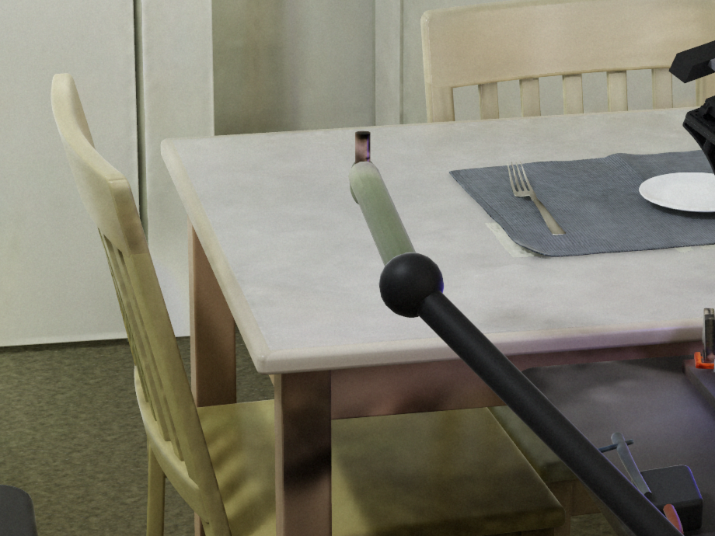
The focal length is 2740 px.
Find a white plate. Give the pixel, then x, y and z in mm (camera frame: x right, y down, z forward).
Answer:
(664,191), at (360, -90, 3214)

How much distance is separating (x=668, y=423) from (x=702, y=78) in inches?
43.23

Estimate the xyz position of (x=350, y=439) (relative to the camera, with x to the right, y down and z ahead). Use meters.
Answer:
(-0.009, 0.207, 3.312)

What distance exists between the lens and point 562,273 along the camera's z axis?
2.981m

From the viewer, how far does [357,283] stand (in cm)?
295.5

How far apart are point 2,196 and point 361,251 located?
1750 millimetres

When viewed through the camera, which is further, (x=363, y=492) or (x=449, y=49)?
(x=449, y=49)

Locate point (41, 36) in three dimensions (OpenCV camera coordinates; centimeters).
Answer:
(-53.0, -38.9, 460.6)

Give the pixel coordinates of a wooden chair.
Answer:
(649,16)

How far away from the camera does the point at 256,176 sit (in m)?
3.302

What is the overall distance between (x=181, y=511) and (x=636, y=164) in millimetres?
1158

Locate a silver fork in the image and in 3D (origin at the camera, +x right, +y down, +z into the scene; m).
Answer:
(527, 193), at (0.200, -0.087, 3.226)

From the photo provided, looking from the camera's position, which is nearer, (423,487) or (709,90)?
(423,487)

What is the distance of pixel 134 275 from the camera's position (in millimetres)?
2905

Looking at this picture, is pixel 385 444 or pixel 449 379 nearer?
pixel 449 379

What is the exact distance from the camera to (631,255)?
9.965 feet

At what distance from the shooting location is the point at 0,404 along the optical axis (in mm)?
4577

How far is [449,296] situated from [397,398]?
0.139 metres

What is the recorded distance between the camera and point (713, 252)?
3046 mm

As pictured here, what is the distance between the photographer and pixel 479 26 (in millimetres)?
3570
